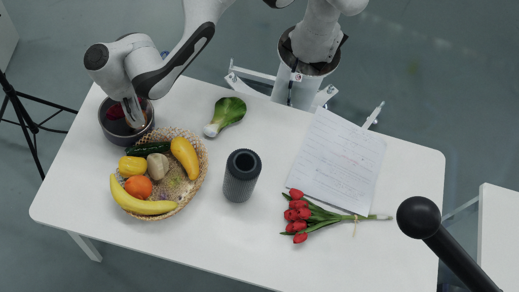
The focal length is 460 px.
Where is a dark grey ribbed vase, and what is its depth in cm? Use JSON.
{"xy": [236, 172], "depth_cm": 122.3}
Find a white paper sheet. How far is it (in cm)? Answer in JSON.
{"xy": [337, 145], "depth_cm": 153.2}
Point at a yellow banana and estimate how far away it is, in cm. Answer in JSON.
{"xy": [159, 206], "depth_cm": 130.6}
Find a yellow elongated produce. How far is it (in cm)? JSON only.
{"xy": [181, 148], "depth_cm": 138.6}
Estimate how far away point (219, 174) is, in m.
1.43
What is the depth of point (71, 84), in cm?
233.7
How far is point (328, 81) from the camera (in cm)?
256.6
